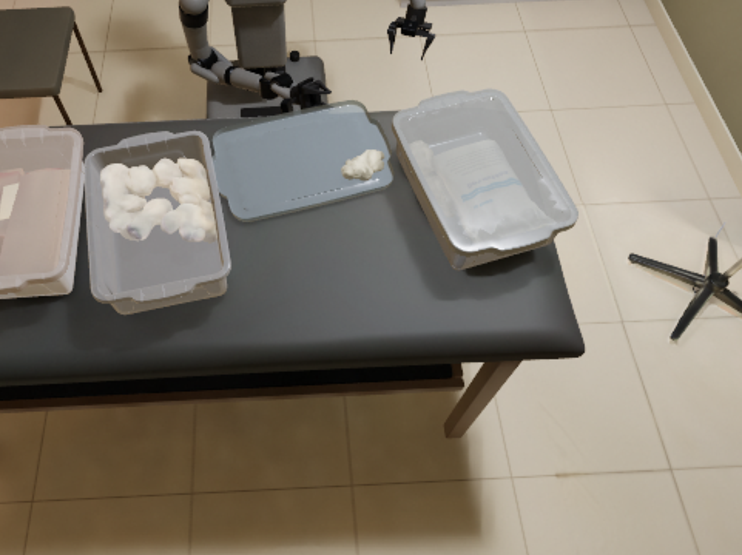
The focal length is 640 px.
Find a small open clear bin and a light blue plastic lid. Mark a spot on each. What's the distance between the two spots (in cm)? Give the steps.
Small open clear bin: pixel (139, 270), depth ≈ 137.1 cm
Light blue plastic lid: pixel (272, 151), depth ≈ 153.1 cm
Gap across the image ≈ 39.4 cm
Depth gap = 153.1 - 137.1 = 16.0 cm
Distance = sqrt(gap across the image^2 + depth gap^2) = sqrt(39.4^2 + 16.0^2) = 42.5 cm
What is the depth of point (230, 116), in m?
2.404
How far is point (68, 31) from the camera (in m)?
2.339
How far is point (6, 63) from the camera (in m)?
2.244
